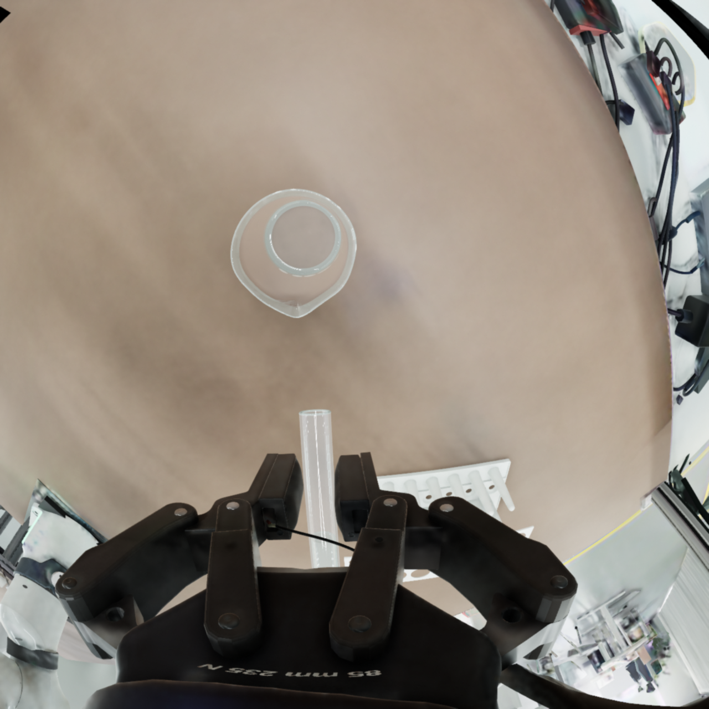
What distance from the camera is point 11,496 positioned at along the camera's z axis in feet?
1.362

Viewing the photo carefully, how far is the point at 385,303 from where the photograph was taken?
32.4 centimetres

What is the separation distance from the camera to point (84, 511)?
42.5 centimetres

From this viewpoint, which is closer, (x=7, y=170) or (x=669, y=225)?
(x=7, y=170)

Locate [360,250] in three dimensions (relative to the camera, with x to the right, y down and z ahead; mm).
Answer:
(6, -92, 302)

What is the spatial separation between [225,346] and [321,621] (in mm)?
301

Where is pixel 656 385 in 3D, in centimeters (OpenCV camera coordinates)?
(45.8, 4.7, 39.6)

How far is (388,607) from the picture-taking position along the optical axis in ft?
0.195

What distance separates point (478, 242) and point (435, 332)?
97 millimetres

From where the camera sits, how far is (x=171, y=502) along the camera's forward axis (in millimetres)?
415

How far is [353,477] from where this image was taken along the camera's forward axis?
5.58 inches

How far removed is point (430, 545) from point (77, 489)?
568 mm

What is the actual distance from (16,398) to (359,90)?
22.46 inches

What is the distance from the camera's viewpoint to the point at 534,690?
1.38 inches

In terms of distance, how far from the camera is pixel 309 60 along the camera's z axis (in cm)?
22.8

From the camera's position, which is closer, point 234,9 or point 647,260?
point 234,9

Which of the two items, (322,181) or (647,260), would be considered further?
(647,260)
